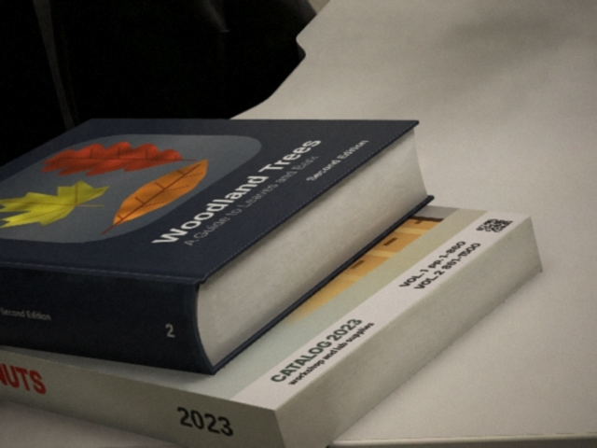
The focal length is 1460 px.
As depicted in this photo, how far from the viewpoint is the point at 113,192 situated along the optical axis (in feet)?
2.506

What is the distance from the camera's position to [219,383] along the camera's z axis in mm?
632

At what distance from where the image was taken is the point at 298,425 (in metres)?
0.612

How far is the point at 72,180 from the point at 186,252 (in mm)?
157

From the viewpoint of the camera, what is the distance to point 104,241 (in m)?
0.697

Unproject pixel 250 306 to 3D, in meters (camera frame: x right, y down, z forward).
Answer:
(-0.022, 0.038, 0.664)

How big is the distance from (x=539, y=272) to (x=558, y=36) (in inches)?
18.10

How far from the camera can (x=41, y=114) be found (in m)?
1.489

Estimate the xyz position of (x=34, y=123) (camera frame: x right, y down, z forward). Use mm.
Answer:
(-267, -101, 1476)

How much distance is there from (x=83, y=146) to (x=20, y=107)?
0.620 m

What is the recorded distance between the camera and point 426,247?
2.394ft

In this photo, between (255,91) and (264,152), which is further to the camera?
(255,91)

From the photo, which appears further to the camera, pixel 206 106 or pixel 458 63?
pixel 206 106

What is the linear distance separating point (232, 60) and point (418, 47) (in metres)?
0.196

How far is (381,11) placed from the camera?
1370mm

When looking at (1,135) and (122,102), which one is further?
(1,135)

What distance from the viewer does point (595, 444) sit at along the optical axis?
596 mm

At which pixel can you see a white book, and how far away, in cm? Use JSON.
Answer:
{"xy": [399, 334], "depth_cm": 66.4}
